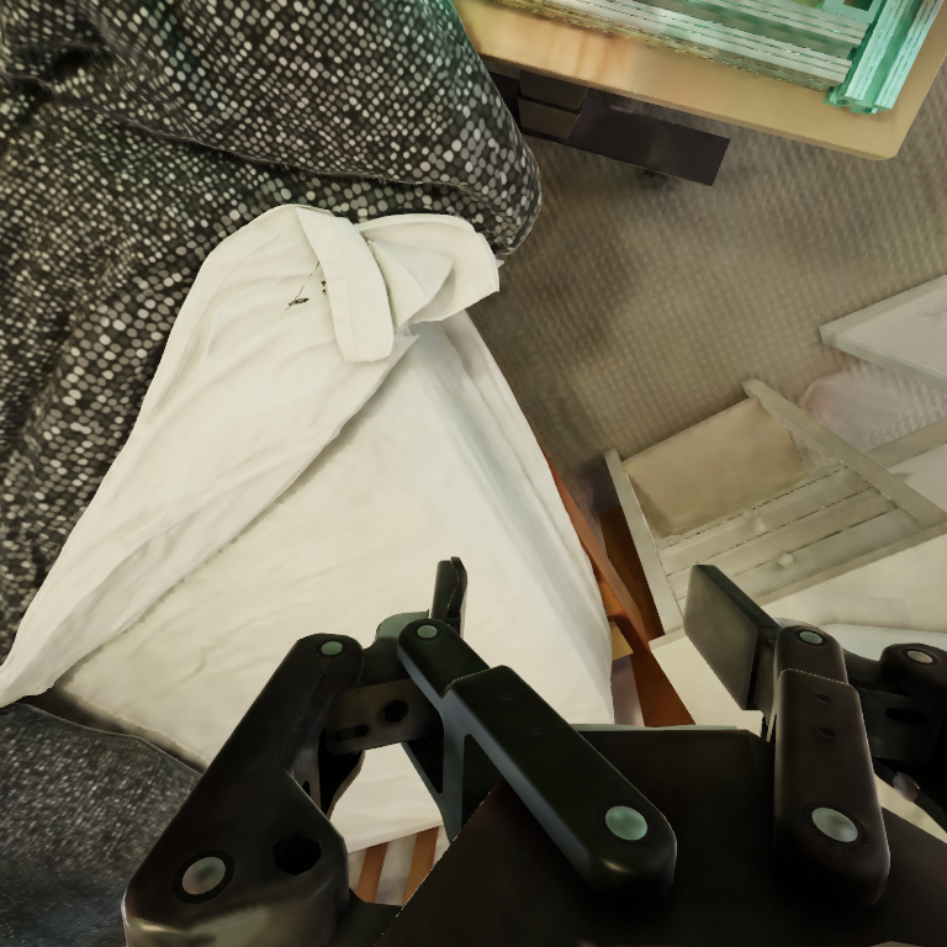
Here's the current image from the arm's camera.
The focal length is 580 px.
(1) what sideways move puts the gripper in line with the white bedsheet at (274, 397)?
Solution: 212 mm to the left
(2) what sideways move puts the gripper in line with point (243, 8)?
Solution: 175 mm to the left
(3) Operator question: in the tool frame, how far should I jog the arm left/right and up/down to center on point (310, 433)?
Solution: 184 mm to the left, 35 mm down
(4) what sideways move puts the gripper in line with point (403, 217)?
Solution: 86 mm to the left
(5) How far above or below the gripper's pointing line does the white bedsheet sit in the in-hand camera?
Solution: 2 mm up
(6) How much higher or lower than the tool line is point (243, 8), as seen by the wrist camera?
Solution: 272 mm up
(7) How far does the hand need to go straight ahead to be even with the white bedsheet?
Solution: 394 mm
